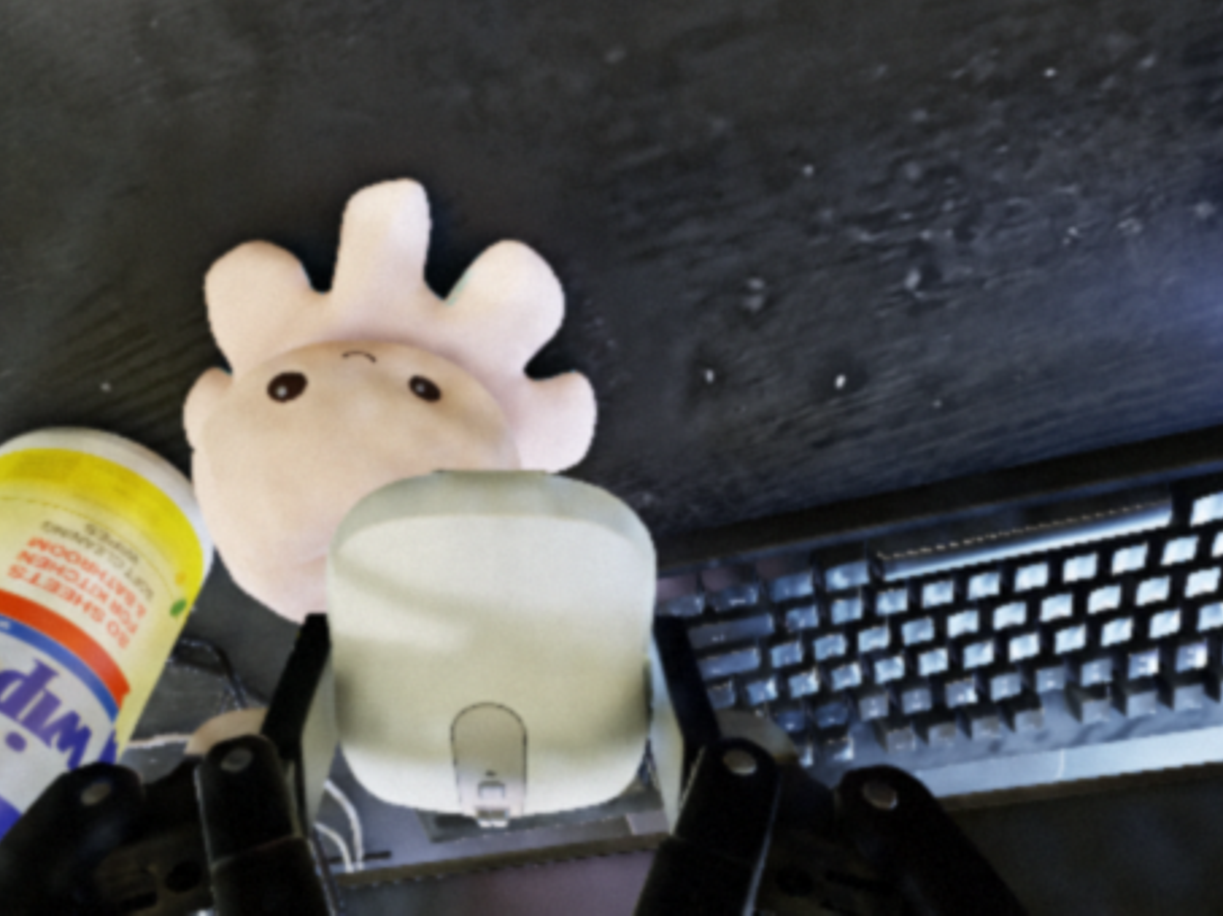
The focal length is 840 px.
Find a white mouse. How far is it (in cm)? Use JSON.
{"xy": [495, 706], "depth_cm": 14.6}
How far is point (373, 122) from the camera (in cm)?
29.8
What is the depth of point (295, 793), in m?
0.14
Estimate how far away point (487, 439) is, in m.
0.27
